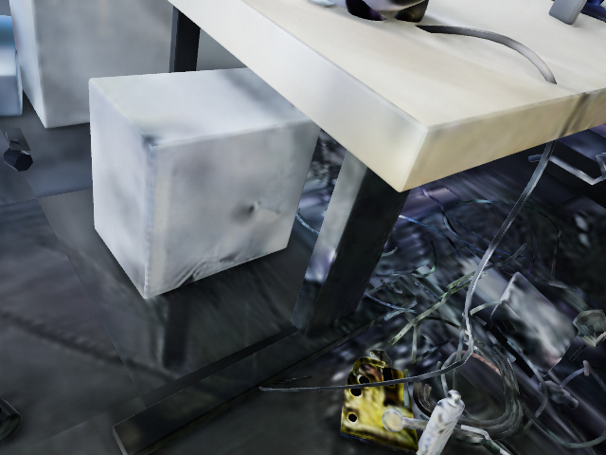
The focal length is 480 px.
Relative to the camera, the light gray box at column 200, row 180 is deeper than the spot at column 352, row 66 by 682 millimeters.
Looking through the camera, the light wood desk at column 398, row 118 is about 186 millimeters away.
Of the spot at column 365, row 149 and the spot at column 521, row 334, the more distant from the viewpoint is the spot at column 521, row 334.
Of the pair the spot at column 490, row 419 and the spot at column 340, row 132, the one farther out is the spot at column 490, row 419.
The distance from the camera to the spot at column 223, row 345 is 969 millimeters.
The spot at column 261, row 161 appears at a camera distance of 970 millimeters.
